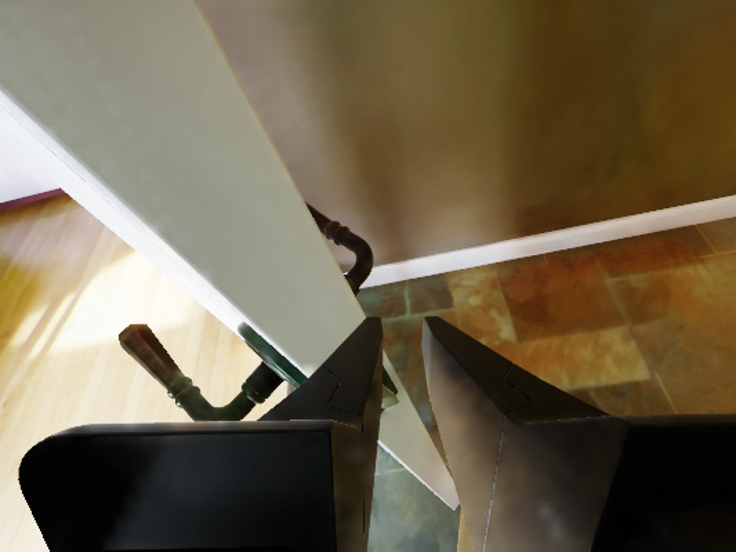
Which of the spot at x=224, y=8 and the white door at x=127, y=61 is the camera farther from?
the spot at x=224, y=8
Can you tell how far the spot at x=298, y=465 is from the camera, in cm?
about 3.5 cm
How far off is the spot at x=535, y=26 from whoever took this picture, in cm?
about 72.6 cm
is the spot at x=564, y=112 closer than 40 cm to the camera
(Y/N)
N
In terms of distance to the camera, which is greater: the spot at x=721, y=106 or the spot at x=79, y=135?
the spot at x=721, y=106
